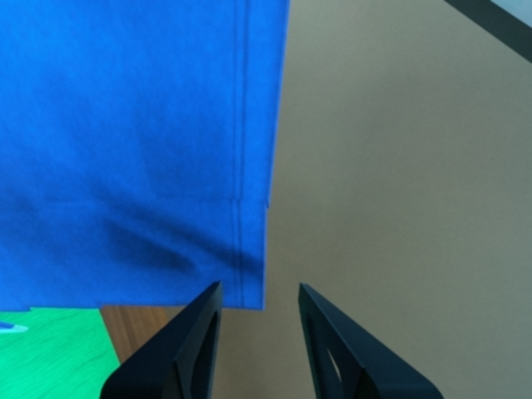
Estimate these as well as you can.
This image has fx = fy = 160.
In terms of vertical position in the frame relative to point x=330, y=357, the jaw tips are further up.
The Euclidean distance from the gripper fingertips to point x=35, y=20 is 15.3 centimeters.
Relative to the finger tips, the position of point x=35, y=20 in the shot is higher.
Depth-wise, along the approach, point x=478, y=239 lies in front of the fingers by 12.5 centimeters.
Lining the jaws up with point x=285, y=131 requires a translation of 6.2 centimeters right and 12.7 centimeters up.
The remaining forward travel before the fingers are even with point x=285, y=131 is 28.4 centimeters.
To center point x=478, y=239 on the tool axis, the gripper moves 30.2 centimeters right and 3.1 centimeters down.
